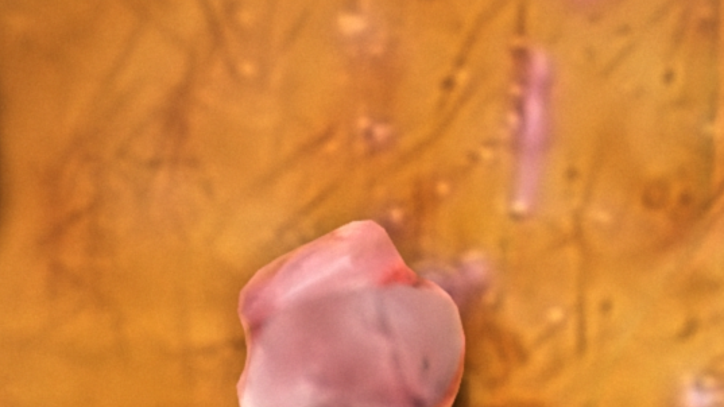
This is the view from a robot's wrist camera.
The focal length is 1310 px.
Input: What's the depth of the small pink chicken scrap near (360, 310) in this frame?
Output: 16.5 centimeters
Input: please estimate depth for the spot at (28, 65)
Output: 18.9 centimeters
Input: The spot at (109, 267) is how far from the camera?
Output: 18.7 centimeters
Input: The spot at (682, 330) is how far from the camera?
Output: 17.6 centimeters
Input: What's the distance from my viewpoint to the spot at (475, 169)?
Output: 18.0 centimeters
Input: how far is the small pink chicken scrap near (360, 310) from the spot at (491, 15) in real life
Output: 4.6 centimeters
